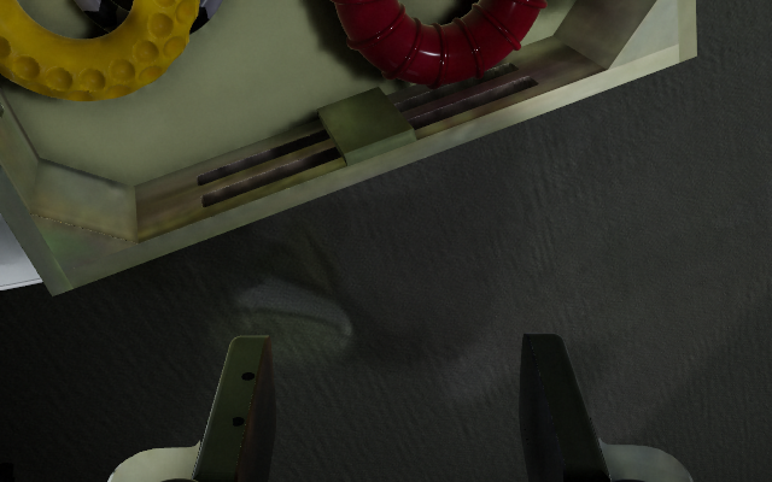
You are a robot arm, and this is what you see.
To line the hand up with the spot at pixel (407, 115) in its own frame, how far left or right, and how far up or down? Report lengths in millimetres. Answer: right 7, down 18
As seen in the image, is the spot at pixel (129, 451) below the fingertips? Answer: Yes
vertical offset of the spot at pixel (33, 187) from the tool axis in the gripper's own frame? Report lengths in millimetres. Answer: down 31
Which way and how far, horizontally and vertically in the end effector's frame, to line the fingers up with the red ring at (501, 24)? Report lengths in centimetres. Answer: right 4.5, up 1.8
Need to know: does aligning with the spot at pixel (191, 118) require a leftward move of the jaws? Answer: Yes
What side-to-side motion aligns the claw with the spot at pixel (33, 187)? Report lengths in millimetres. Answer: left 136
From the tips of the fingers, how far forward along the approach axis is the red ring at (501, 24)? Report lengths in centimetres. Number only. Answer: 21.1
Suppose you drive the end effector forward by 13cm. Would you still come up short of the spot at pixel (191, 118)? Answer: Yes
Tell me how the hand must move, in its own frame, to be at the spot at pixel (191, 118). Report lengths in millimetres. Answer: left 85, down 19, forward 202
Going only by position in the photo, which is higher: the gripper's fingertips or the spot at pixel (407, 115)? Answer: The spot at pixel (407, 115)
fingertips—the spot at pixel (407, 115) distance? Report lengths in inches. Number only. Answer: 8.0
